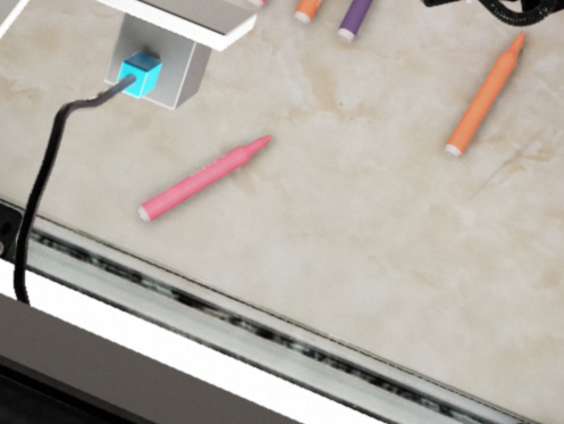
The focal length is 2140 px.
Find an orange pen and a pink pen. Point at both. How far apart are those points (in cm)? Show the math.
Orange pen: pixel (463, 127), depth ≈ 170.6 cm
Pink pen: pixel (154, 209), depth ≈ 169.0 cm
Difference in the image plane ≈ 25.4 cm
Depth difference = 170.6 - 169.0 = 1.6 cm
Total distance = sqrt(difference in the image plane^2 + depth difference^2) = sqrt(25.4^2 + 1.6^2) = 25.5 cm
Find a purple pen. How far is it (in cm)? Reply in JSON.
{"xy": [344, 34], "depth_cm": 174.6}
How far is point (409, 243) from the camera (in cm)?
168.5
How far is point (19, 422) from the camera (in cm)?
67.2
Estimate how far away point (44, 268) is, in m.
1.689
